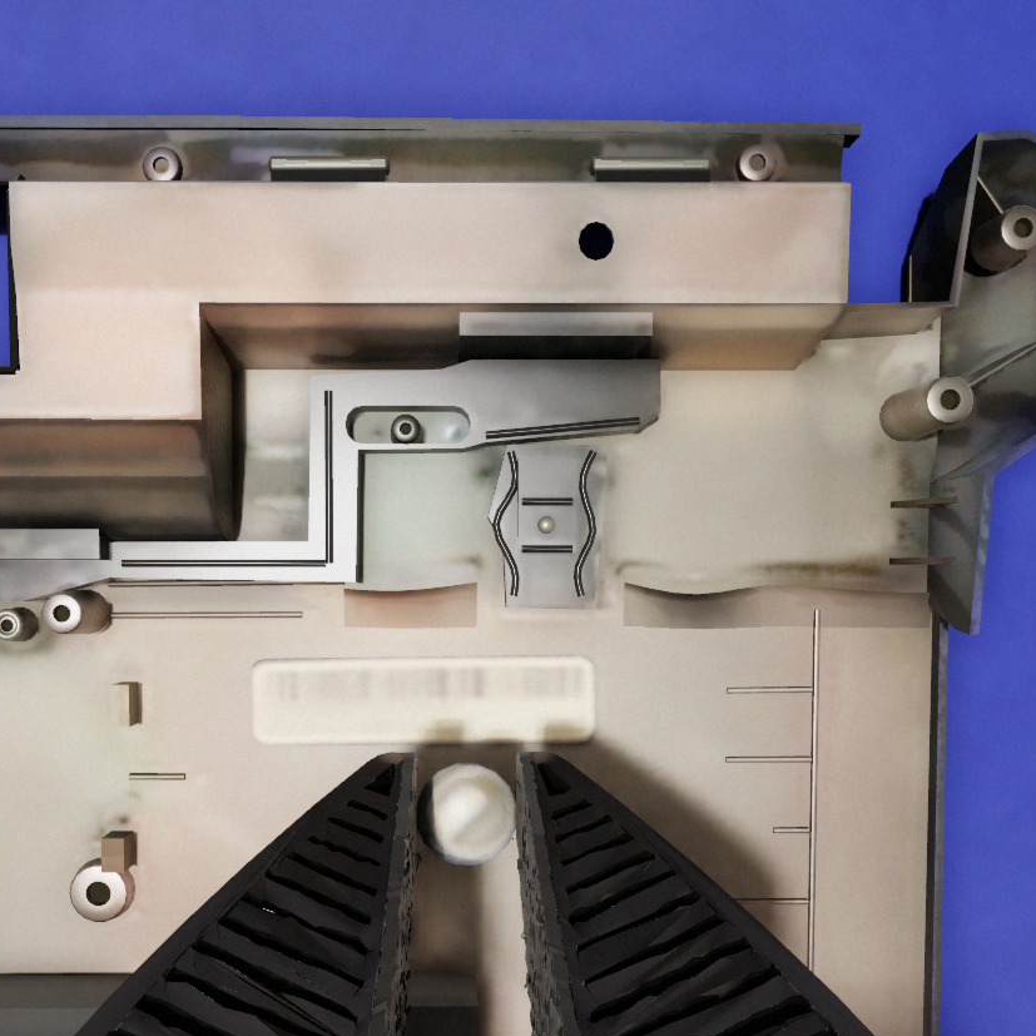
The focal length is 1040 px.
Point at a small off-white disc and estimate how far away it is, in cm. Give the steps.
Pixel: (465, 813)
Edge pixels: (466, 763), (466, 865)
Size in pixels = 865 − 763 = 102 px
Real size ≈ 1.2 cm
Depth = focal length × real size / size in pixels = 1040 × 1.2 / 102 = 12.2 cm
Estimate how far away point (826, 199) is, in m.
0.133
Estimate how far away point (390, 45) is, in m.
0.157
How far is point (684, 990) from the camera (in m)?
0.087
